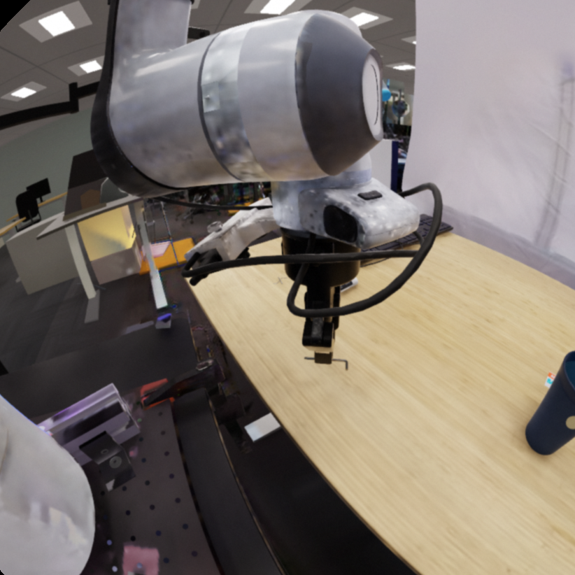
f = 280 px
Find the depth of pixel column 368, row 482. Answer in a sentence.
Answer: In this image, the depth of pixel column 368, row 482 is roughly 24.1cm.
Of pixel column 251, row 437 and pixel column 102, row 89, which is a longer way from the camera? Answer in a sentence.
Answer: Depth comparison of pixel column 251, row 437 and pixel column 102, row 89: the farther is pixel column 251, row 437.
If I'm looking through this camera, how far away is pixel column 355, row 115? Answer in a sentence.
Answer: From the lens, pixel column 355, row 115 is about 10.4cm away.
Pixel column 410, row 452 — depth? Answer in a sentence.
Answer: The camera is separated from pixel column 410, row 452 by 26.2cm.
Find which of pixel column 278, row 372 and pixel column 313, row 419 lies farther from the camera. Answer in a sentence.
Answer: For pixel column 278, row 372 versus pixel column 313, row 419, the deeper object is pixel column 278, row 372.
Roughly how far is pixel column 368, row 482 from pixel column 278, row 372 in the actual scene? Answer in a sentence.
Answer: The vector from pixel column 368, row 482 to pixel column 278, row 372 has a length of 19.9cm.
